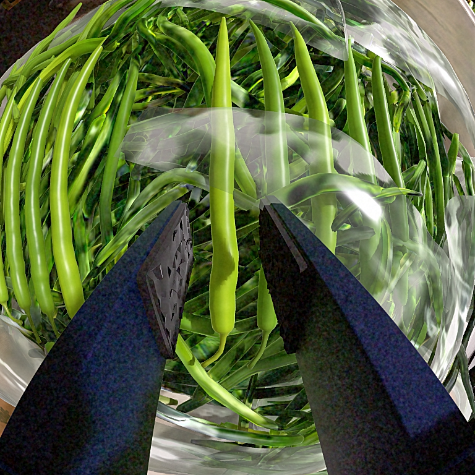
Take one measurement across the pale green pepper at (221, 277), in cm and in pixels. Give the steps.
Real span: about 1.3 cm
Edges: (210, 277), (237, 278)
Span in the image = sqrt((237 - 210)^2 + (278 - 277)^2) = 27 px
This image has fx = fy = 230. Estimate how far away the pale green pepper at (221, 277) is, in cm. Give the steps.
Distance = focal length * real span / span in the image = 230 * 1.3 / 27 = 11.1 cm
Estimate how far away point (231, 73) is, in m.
0.131
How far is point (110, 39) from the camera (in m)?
0.105
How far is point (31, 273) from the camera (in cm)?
10.6
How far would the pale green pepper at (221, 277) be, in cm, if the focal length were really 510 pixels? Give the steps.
Distance = focal length * real span / span in the image = 510 * 1.3 / 27 = 24.6 cm
